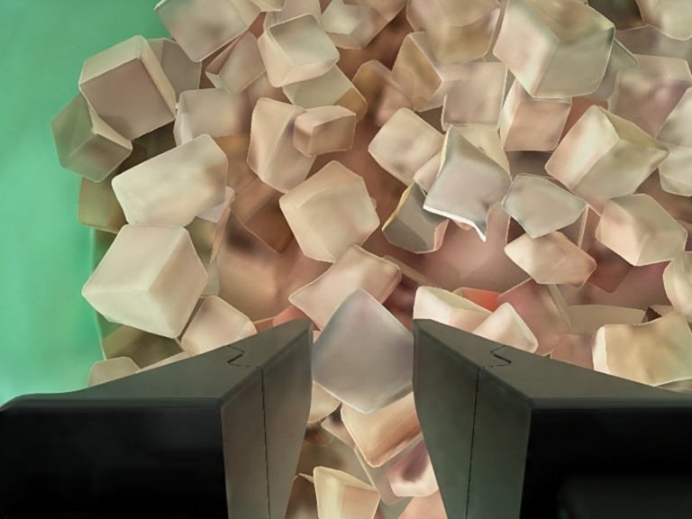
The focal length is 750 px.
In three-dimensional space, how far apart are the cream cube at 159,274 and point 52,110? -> 84 millimeters.
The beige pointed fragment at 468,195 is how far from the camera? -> 217 millimeters.
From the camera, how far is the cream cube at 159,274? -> 215 millimeters.
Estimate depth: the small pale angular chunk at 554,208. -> 209 millimeters.
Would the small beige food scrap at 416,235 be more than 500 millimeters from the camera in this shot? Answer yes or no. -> No.
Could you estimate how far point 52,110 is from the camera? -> 257 millimeters.
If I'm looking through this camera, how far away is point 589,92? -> 226 millimeters.
